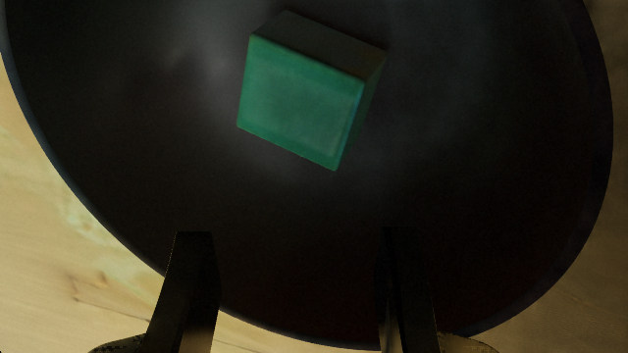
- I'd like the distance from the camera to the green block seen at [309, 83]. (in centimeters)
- 16.7 centimeters or so.
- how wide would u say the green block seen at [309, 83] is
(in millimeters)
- Roughly 44 millimeters.
